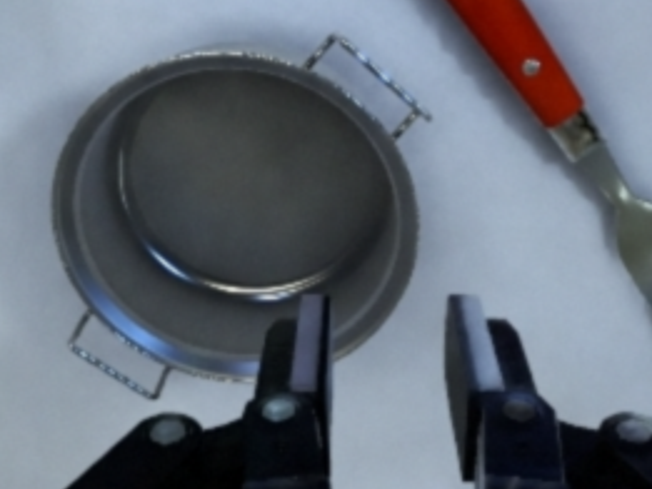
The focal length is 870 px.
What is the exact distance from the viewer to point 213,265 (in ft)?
0.954

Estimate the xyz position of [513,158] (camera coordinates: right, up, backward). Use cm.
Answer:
(5.9, 2.7, -27.1)

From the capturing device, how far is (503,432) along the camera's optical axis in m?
0.140

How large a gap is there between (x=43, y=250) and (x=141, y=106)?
64mm

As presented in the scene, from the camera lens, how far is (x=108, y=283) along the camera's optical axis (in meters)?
0.259

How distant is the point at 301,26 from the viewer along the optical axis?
255 millimetres

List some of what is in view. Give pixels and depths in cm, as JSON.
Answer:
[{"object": "low steel pot", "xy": [176, 168], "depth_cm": 27.5}]

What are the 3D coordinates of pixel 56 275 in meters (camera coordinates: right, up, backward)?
(-0.091, -0.011, -0.296)

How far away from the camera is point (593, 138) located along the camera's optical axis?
25.5 cm

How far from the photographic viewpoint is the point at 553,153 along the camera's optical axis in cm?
27.0

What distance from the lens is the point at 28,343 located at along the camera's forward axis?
0.309 metres

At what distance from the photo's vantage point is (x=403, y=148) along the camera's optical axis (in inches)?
10.66

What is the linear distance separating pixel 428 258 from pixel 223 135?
78mm
